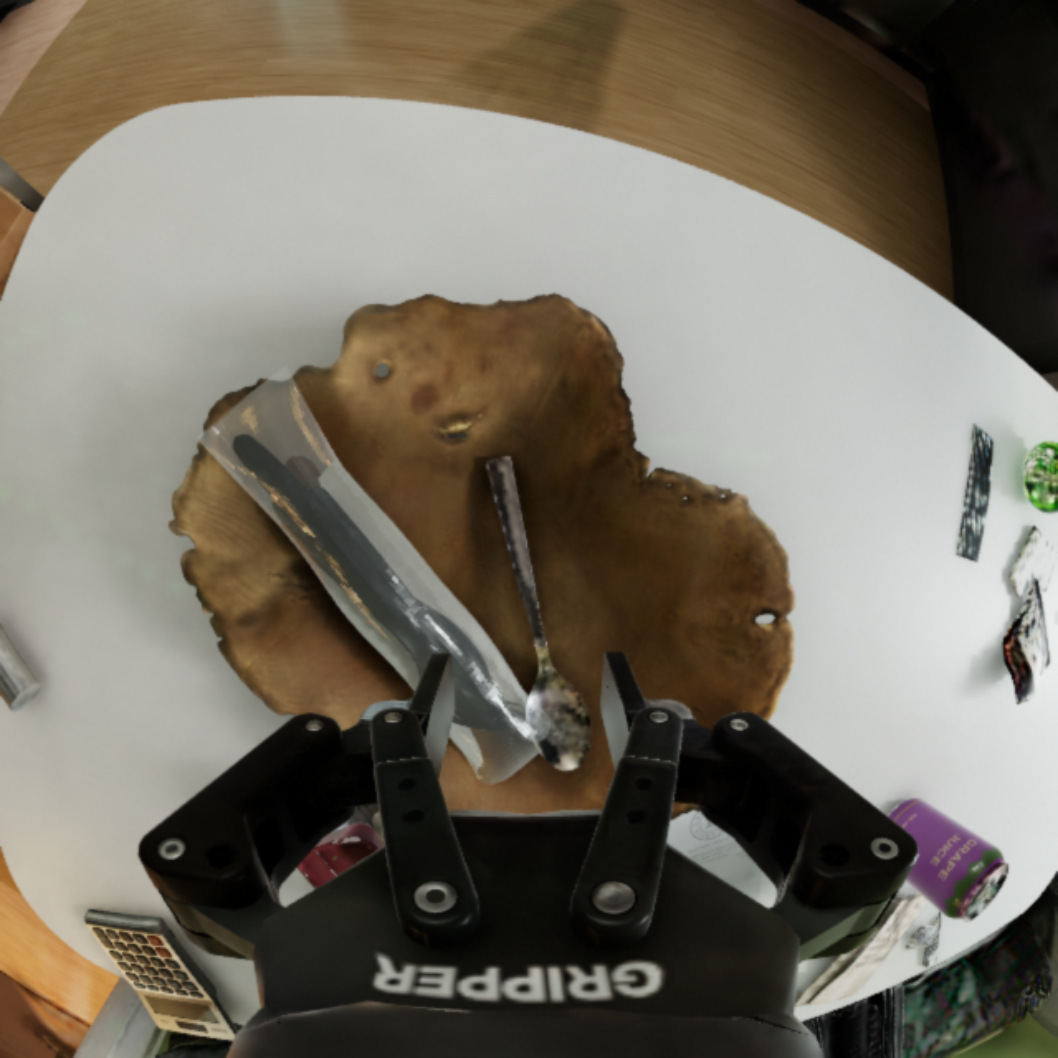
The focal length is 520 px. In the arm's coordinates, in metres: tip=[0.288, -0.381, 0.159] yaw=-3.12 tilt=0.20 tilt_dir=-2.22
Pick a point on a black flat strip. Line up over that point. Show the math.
Black flat strip: pixel (972, 511)
Spot straight below the gripper: (504, 609)
Offset right in the picture ≈ 0.377 m
Offset up in the picture ≈ 0.054 m
Picture right, in the arm's axes = (cos(yaw), sin(yaw)) = (cos(-3.12), sin(-3.12)) = (-1.000, -0.022)
Picture up, in the arm's axes = (-sin(yaw), cos(yaw)) = (0.022, -1.000)
Move = offset right * picture right + offset up * picture up = 0.377 * (-1.000, -0.022) + 0.054 * (0.022, -1.000) = (-0.376, -0.062) m
Goal = tip + move = (0.288, -0.381) + (-0.376, -0.062) = (-0.088, -0.443) m
Length of the move = sqrt((-0.376)^2 + (-0.062)^2) = 0.381 m
Lined up already (within 0.02 m)? 0.381 >= 0.02, so no
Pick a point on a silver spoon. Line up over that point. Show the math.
Silver spoon: pixel (571, 752)
Spot straight below the gripper: (504, 609)
Offset right in the picture ≈ 0.033 m
Offset up in the picture ≈ -0.076 m
Picture right, in the arm's axes = (cos(yaw), sin(yaw)) = (cos(-3.12), sin(-3.12)) = (-1.000, -0.022)
Picture up, in the arm's axes = (-sin(yaw), cos(yaw)) = (0.022, -1.000)
Move = offset right * picture right + offset up * picture up = 0.033 * (-1.000, -0.022) + (-0.076) * (0.022, -1.000) = (-0.035, 0.075) m
Goal = tip + move = (0.288, -0.381) + (-0.035, 0.075) = (0.253, -0.306) m
Length of the move = sqrt((-0.035)^2 + 0.075^2) = 0.083 m
Lined up already (within 0.02 m)? 0.083 >= 0.02, so no
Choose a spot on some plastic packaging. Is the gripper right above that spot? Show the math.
Plastic packaging: pixel (298, 500)
Spot straight below the gripper: (504, 609)
Offset right in the picture ≈ -0.086 m
Offset up in the picture ≈ 0.057 m
Picture right, in the arm's axes = (cos(yaw), sin(yaw)) = (cos(-3.12), sin(-3.12)) = (-1.000, -0.022)
Picture up, in the arm's axes = (-sin(yaw), cos(yaw)) = (0.022, -1.000)
Move = offset right * picture right + offset up * picture up = -0.086 * (-1.000, -0.022) + 0.057 * (0.022, -1.000) = (0.087, -0.055) m
Goal = tip + move = (0.288, -0.381) + (0.087, -0.055) = (0.375, -0.436) m
Length of the move = sqrt(0.087^2 + (-0.055)^2) = 0.103 m
Lined up (within 0.02 m)? 0.103 >= 0.02, so no
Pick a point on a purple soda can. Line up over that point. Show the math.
Purple soda can: pixel (936, 875)
Spot straight below the gripper: (504, 609)
Offset right in the picture ≈ 0.314 m
Offset up in the picture ≈ -0.217 m
Picture right, in the arm's axes = (cos(yaw), sin(yaw)) = (cos(-3.12), sin(-3.12)) = (-1.000, -0.022)
Picture up, in the arm's axes = (-sin(yaw), cos(yaw)) = (0.022, -1.000)
Move = offset right * picture right + offset up * picture up = 0.314 * (-1.000, -0.022) + (-0.217) * (0.022, -1.000) = (-0.319, 0.210) m
Goal = tip + move = (0.288, -0.381) + (-0.319, 0.210) = (-0.031, -0.171) m
Length of the move = sqrt((-0.319)^2 + 0.210^2) = 0.382 m
Lined up already (within 0.02 m)? 0.382 >= 0.02, so no
